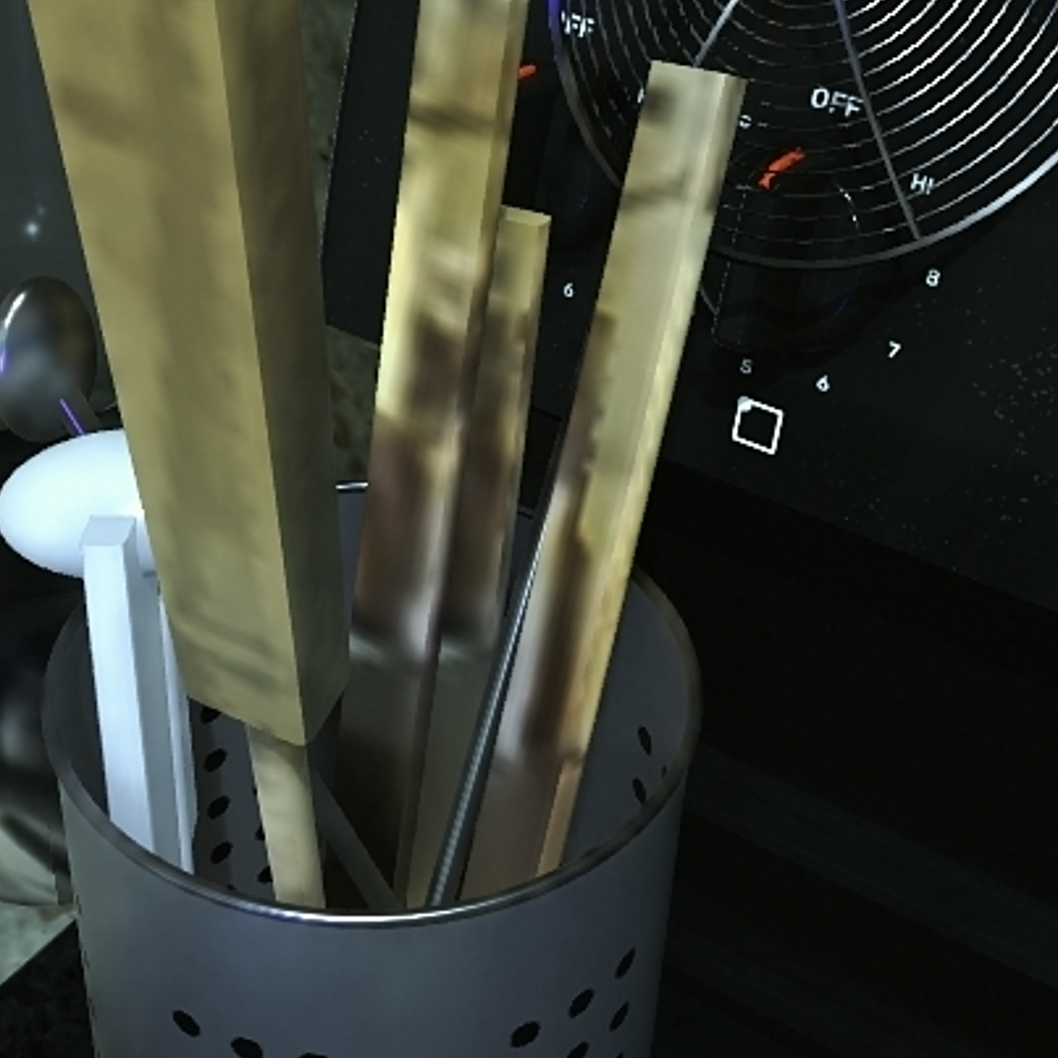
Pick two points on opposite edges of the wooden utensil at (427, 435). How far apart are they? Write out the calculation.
Actual size: about 2.1 cm
Endpoints: (373, 429), (469, 440)
Size in pixels = sqrt((469 - 373)^2 + (440 - 429)^2) = 97 px
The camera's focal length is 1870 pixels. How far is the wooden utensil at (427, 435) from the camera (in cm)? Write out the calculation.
Distance from the camera = focal length * actual size / size in pixels = 1870 * 2.1 / 97 = 40.5 cm
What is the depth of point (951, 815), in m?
0.534
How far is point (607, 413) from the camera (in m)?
0.371
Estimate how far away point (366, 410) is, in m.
0.759
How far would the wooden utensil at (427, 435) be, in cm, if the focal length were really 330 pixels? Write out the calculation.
Distance from the camera = focal length * actual size / size in pixels = 330 * 2.1 / 97 = 7.1 cm
